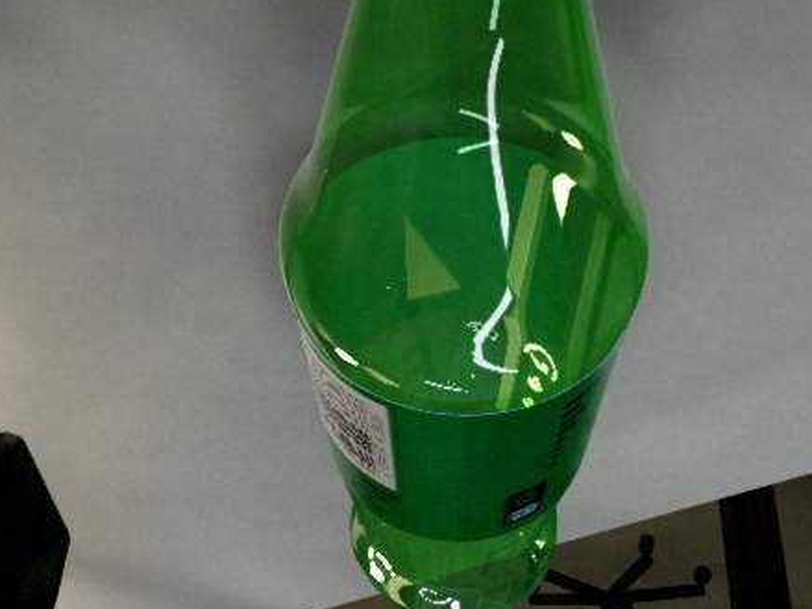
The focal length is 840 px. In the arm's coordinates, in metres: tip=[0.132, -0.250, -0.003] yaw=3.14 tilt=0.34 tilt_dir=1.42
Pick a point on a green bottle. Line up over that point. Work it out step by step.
Green bottle: at (476, 150)
Spot straight below the gripper: (456, 305)
Offset right in the image ≈ 0.002 m
Offset up in the image ≈ 0.022 m
Image right, in the arm's axes = (cos(yaw), sin(yaw)) = (cos(3.14), sin(3.14)) = (-1.000, 0.002)
Image up, in the arm's axes = (-sin(yaw), cos(yaw)) = (-0.002, -1.000)
Move = offset right × image right + offset up × image up = 0.002 × (-1.000, 0.002) + 0.022 × (-0.002, -1.000) = (-0.002, -0.022) m
Target = tip + move = (0.132, -0.250) + (-0.002, -0.022) = (0.130, -0.272) m
Distance to move = √((-0.002)² + (-0.022)²) = 0.022 m
Lined up to begin with (within 0.02 m)? 0.022 ≥ 0.02, so no
